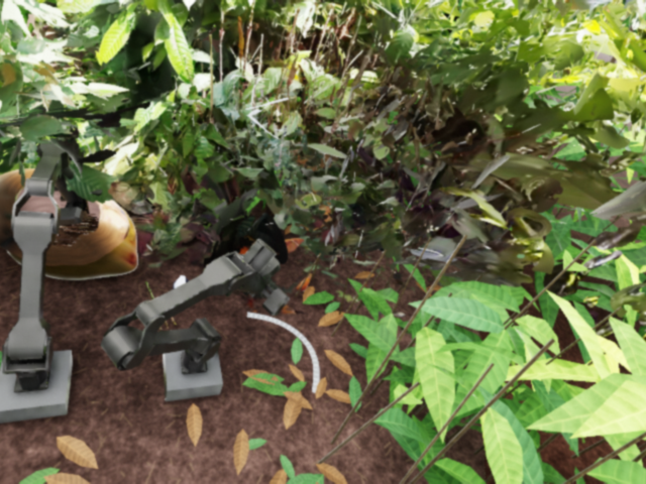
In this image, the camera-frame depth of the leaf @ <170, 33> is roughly 48.8 inches.
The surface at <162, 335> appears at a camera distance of 35.0 inches.
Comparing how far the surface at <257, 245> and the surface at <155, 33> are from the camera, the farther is the surface at <155, 33>.
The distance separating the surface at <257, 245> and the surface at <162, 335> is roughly 11.2 inches.
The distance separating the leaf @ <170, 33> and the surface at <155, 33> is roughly 1.9 inches.
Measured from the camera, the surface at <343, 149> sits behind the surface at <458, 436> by 24.2 inches.
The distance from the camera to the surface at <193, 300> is 33.3 inches.
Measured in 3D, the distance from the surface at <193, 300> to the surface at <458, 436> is 22.3 inches.
